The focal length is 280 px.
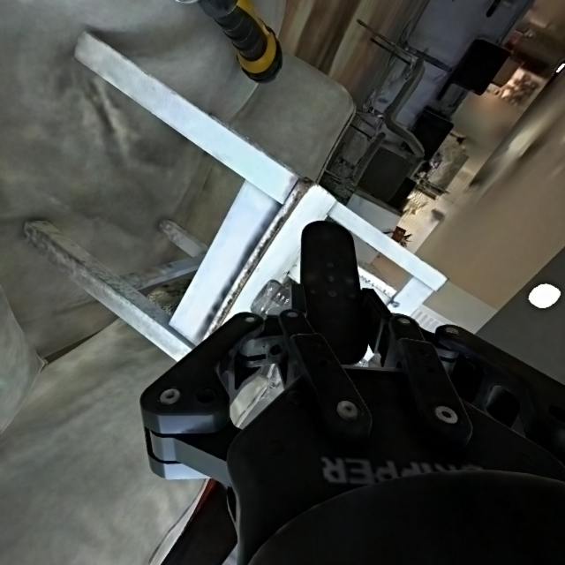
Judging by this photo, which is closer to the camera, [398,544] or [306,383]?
[398,544]

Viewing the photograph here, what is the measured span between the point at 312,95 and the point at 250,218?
0.462 m

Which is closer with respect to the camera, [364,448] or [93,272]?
[364,448]

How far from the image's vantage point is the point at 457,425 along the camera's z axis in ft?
0.227

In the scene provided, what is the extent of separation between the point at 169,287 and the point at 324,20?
161.4cm

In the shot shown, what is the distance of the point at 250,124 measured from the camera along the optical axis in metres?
0.632

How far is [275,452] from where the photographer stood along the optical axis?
6.6cm

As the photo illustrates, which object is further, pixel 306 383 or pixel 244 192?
pixel 244 192

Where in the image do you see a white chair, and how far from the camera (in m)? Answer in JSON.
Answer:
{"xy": [253, 253], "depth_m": 0.285}

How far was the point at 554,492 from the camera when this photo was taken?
0.036 m

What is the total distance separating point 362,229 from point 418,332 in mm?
415

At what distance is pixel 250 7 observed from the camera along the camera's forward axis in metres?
0.327

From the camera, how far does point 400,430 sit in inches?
2.91

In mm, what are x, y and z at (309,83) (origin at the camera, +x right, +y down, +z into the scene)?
(57, -421, 591)

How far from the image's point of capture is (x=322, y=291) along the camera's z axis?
167mm

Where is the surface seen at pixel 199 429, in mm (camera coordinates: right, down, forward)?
(-22, 39, 75)

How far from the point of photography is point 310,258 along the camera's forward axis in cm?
18.3

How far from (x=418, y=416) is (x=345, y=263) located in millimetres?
119
